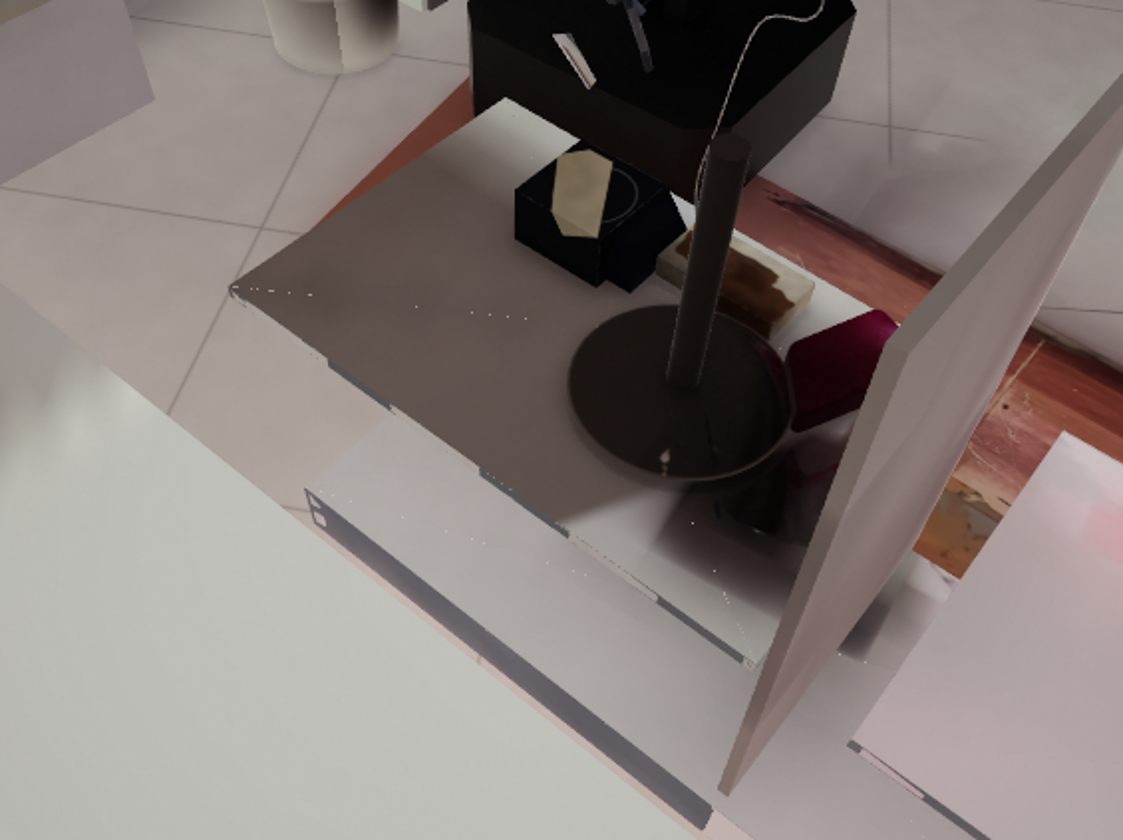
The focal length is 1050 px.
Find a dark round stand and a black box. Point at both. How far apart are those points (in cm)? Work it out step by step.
Dark round stand: at (704, 421), depth ~ 110.7 cm
Black box: at (583, 209), depth ~ 121.4 cm
Gap across the image ~ 28.1 cm
Depth gap = 121.4 - 110.7 = 10.7 cm
Straight-line distance = sqrt(gap across the image**2 + depth gap**2) = sqrt(28.1**2 + 10.7**2) = 30.1 cm
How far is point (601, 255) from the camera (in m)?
1.208
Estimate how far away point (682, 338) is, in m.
1.064
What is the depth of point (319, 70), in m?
2.287
